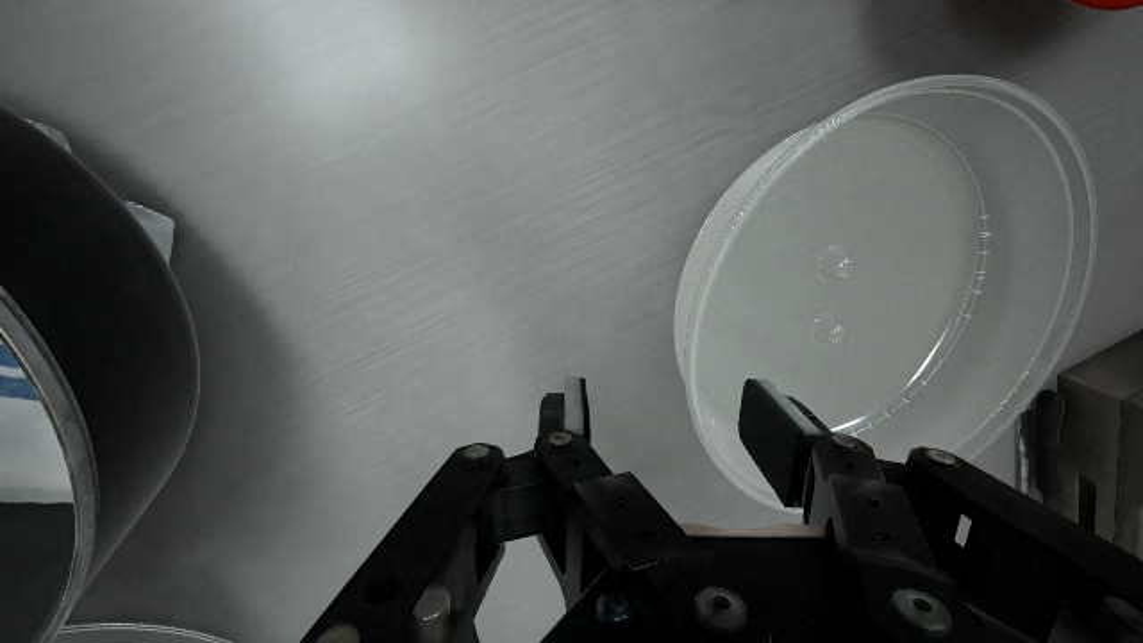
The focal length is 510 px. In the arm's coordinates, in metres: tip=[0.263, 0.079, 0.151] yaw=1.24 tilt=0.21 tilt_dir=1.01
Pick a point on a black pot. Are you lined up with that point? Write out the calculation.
Black pot: pixel (106, 375)
Going straight down, the gripper lands at: (566, 283)
Error right in the image: about -0.176 m
Error up in the image: about 0.003 m
Image right, in the arm's axes = (cos(yaw), sin(yaw)) = (cos(1.24), sin(1.24)) = (0.325, 0.946)
Image up, in the arm's axes = (-sin(yaw), cos(yaw)) = (-0.946, 0.325)
Move = error right * image right + error up * image up = -0.176 * (0.325, 0.946) + 0.003 * (-0.946, 0.325) = (-0.060, -0.166) m
Target = tip + move = (0.263, 0.079) + (-0.060, -0.166) = (0.203, -0.087) m
Distance to move = sqrt((-0.060)^2 + (-0.166)^2) = 0.177 m
Lined up (within 0.02 m)? 0.177 >= 0.02, so no
